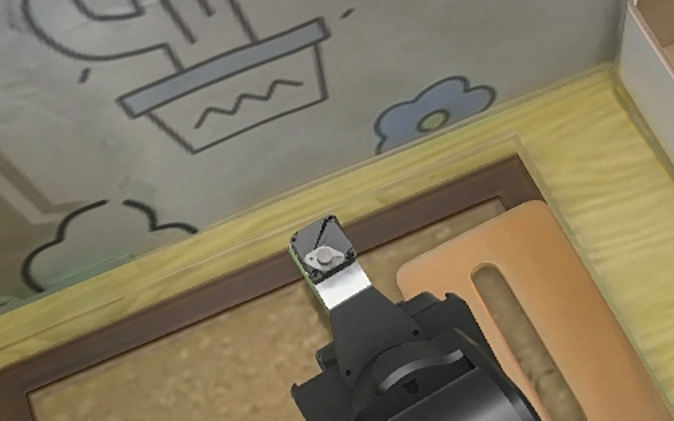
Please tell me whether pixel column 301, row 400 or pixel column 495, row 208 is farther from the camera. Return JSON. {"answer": "pixel column 495, row 208"}
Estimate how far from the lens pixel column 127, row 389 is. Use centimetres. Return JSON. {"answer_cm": 77.3}
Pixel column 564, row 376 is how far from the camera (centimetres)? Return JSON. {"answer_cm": 73.8}
